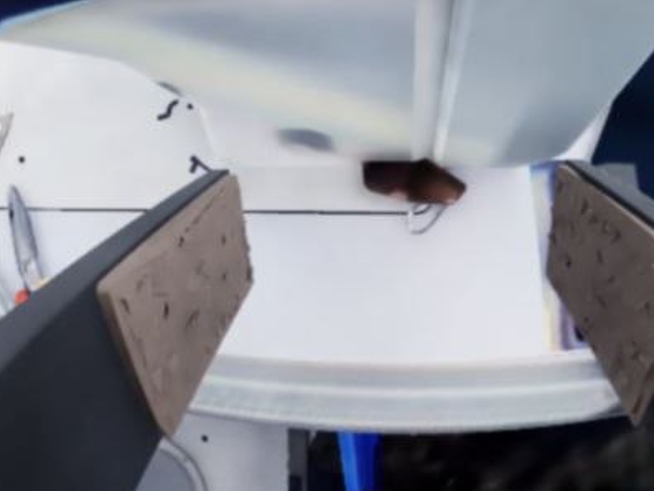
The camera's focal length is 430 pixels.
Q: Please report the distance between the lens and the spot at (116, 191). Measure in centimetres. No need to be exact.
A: ~26 centimetres
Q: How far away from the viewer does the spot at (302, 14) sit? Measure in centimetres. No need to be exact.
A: ~11 centimetres
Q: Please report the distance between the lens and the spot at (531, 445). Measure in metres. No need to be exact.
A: ~0.42 metres
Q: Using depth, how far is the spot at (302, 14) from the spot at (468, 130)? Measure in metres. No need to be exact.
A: ~0.10 metres
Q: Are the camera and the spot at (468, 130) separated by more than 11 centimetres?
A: yes
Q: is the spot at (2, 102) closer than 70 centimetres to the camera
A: yes
